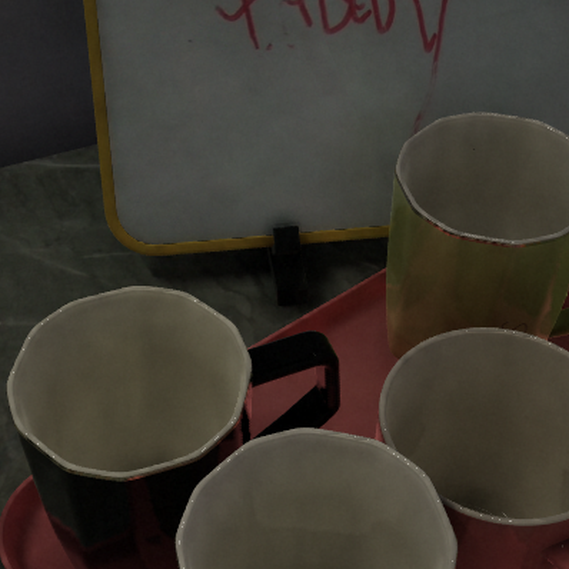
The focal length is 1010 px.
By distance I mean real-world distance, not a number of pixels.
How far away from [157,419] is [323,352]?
92 mm

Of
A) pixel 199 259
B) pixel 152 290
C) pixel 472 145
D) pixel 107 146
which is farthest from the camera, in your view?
pixel 199 259

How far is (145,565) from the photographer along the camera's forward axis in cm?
36.1

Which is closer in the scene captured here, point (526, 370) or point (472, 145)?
point (526, 370)

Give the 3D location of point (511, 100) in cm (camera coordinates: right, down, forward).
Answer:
(11.5, -9.4, 52.1)

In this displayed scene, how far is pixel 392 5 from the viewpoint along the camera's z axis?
19.91 inches

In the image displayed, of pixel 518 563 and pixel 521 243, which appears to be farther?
pixel 521 243

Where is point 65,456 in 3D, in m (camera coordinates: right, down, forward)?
(-0.088, 0.069, 0.401)

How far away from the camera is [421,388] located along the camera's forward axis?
0.39 meters

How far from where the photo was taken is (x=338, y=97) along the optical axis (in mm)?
511

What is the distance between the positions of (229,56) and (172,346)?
177 mm

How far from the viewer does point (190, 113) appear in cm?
50.4

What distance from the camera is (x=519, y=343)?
37.5 centimetres

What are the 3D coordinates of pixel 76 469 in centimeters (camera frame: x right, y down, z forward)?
(-6.6, 5.9, 31.8)

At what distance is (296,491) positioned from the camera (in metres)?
0.35

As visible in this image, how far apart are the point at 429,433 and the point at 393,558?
0.07 meters

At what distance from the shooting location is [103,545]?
0.35 metres

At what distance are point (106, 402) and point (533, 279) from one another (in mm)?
179

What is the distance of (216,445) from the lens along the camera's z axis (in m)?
0.33

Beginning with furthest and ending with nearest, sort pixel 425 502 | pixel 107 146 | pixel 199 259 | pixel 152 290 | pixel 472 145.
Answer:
pixel 199 259
pixel 107 146
pixel 472 145
pixel 152 290
pixel 425 502

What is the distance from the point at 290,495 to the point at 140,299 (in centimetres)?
9.1

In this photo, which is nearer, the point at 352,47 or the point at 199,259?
the point at 352,47

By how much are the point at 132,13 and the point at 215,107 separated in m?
0.06
